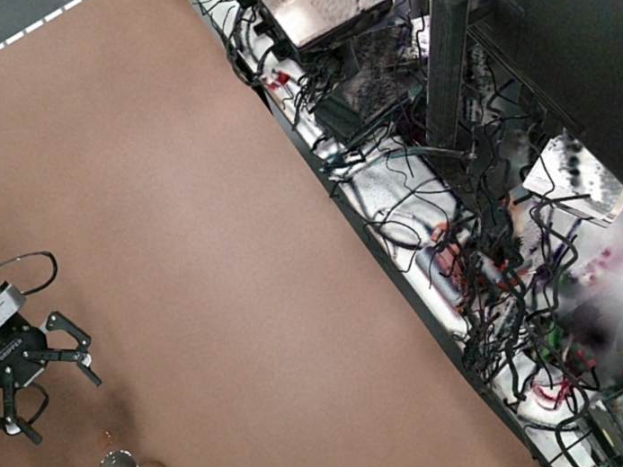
(1) Please give distance of the spot at (329, 277) from the spot at (102, 83). Measure in cm.
Solution: 52.6
(2) camera to the spot at (155, 237) distance pls
Measure in cm.
Solution: 104.2
(3) If I'm looking through this camera, how far away is the spot at (102, 83) (cm)?
Solution: 116.5
(4) Please report the distance between the lens and the spot at (226, 356). Measure in cm.
Solution: 96.0
(5) Based on this photo, what's the distance between the spot at (226, 356) and the spot at (369, 314) (cm)?
Solution: 20.1
